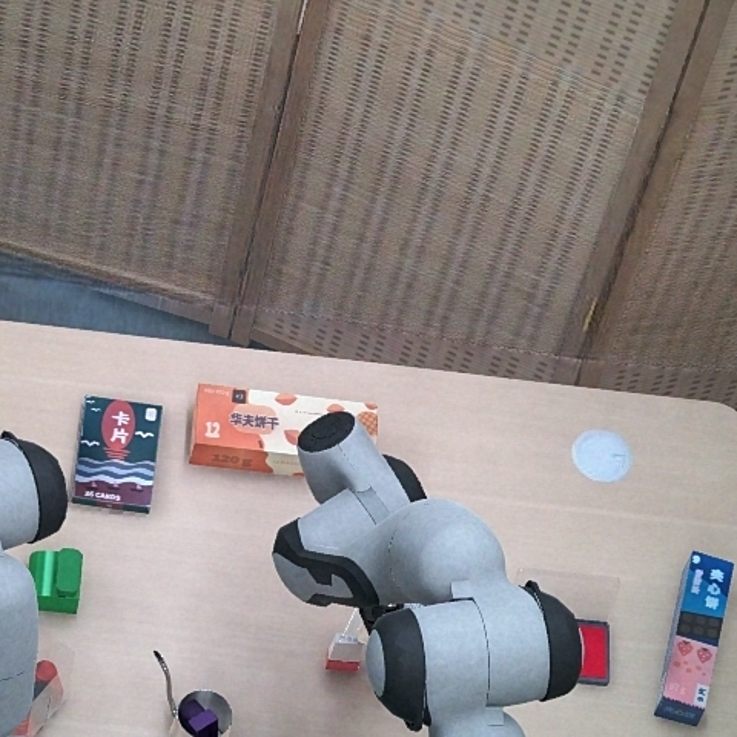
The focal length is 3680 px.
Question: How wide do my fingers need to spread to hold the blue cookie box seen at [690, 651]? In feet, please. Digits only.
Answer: 0.2

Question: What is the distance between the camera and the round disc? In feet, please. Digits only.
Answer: 15.1

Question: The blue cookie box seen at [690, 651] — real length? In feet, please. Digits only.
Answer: 0.7

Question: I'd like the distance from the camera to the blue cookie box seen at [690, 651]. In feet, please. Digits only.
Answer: 14.5

